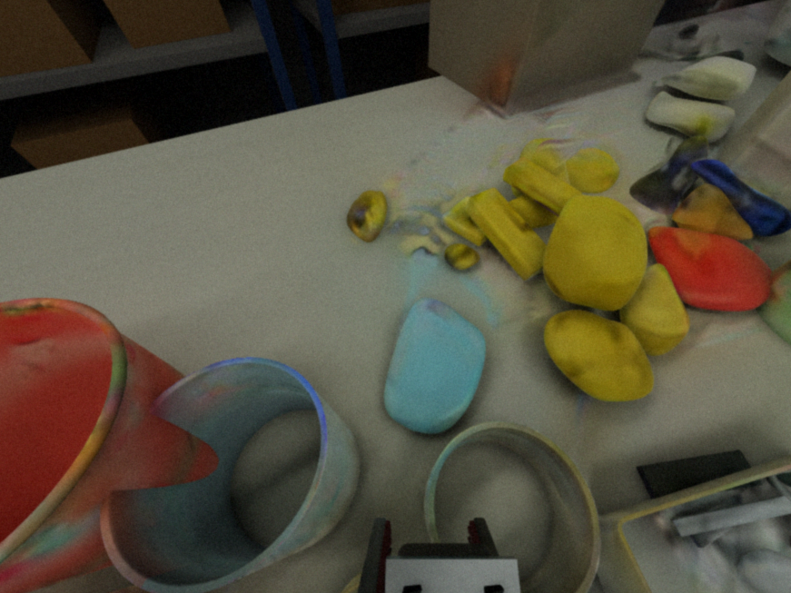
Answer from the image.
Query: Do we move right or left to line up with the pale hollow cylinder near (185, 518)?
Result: Left.
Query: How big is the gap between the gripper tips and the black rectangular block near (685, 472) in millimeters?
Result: 194 millimeters.
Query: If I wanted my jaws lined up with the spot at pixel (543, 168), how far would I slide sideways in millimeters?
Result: Right: 134 millimeters.
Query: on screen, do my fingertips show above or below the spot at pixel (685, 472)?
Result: Below.
